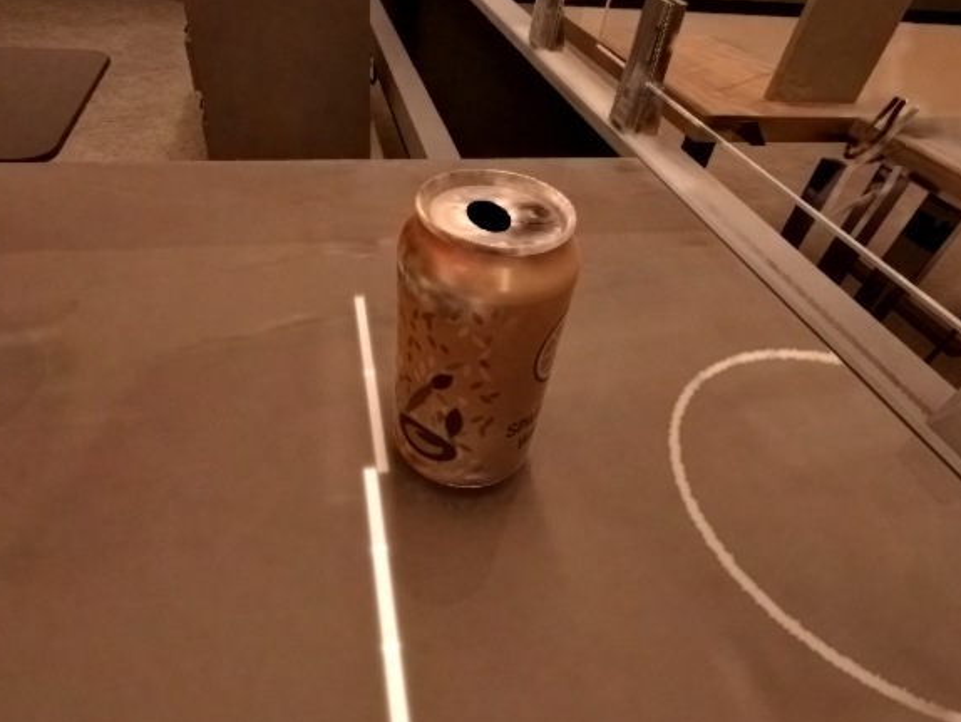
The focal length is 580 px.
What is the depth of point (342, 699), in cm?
19.8
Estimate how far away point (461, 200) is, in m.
0.202
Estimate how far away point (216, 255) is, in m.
0.378
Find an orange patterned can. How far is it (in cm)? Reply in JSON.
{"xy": [452, 376], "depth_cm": 20.8}
